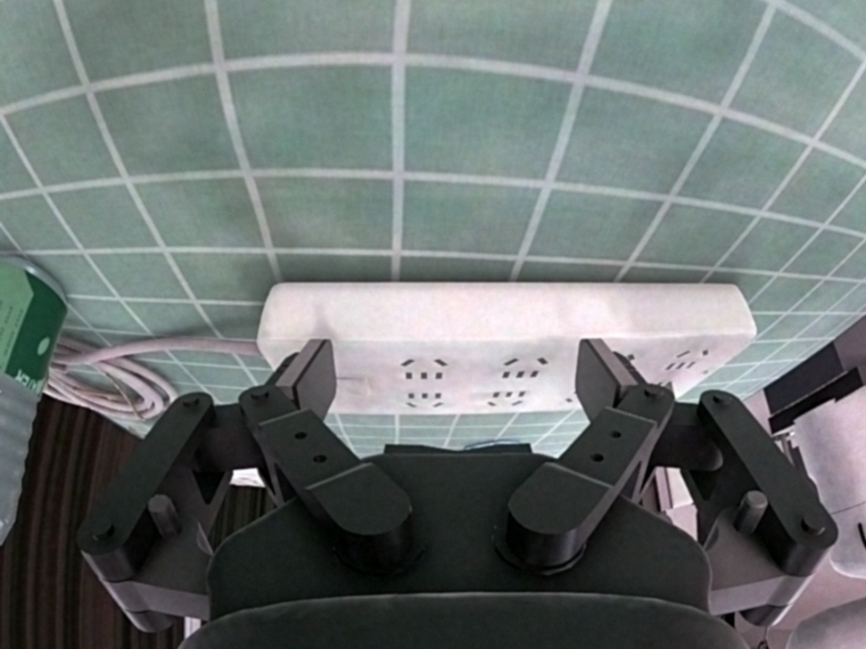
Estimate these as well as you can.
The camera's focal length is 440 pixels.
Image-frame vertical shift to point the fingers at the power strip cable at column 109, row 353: down
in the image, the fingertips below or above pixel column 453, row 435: above
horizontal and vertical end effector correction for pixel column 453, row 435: 0.0 inches left, 6.6 inches down
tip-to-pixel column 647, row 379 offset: 3.9 inches right, 1.4 inches down, 1.7 inches forward
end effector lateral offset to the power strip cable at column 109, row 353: 8.2 inches left
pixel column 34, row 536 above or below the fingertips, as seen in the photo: below
